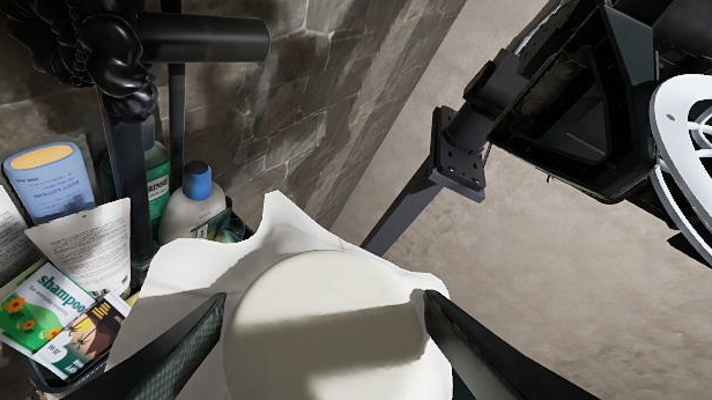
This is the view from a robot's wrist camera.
Which one, up or down in the camera frame, makes the tool point straight at the brown sachet at (60, 352)? Down
Is the brown sachet at (60, 352) further left than the gripper is? Answer yes or no. Yes
How far in the gripper's pointing direction does the green sachet at (43, 308) lie beyond the fingertips, in centimeters? 15.4 cm
Sideways distance, fingertips to the white bottle at (186, 212), in centimeters? Left: 17.1 cm
Operator check: the green sachet at (43, 308) left or right of TCP? Left
From the fingertips, how far forward (along the gripper axis) is the brown sachet at (60, 352), in centimeters? 14.9 cm
